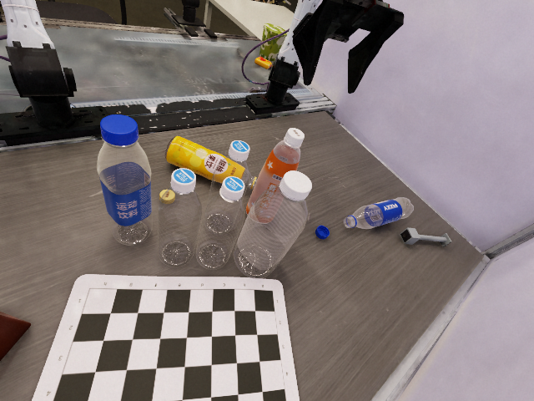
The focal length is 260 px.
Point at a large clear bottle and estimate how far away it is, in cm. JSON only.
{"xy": [274, 235], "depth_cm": 37.8}
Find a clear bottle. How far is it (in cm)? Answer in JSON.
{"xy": [178, 248], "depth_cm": 40.8}
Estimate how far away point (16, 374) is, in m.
0.319
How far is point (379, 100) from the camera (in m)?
0.941
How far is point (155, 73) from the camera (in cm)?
82.6
